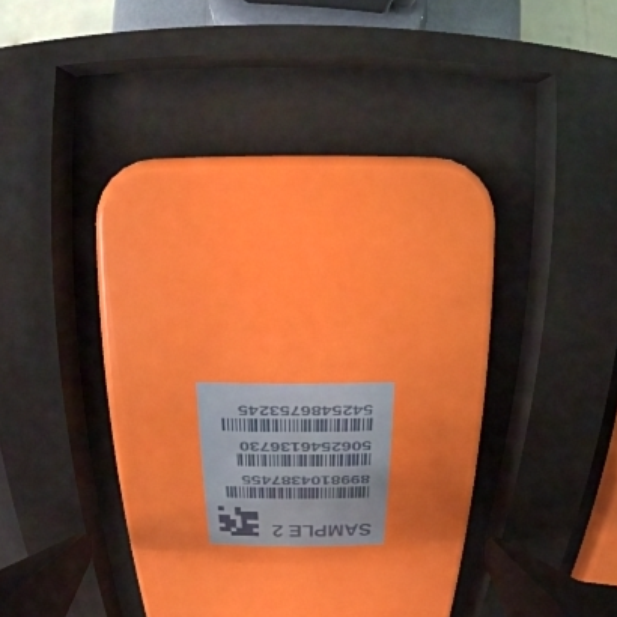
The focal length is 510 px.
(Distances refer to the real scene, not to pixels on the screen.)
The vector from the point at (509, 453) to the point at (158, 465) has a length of 0.08 metres.
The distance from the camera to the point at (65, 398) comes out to 0.10 metres.
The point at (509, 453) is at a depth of 0.11 metres.
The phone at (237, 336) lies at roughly 0.09 metres from the camera.
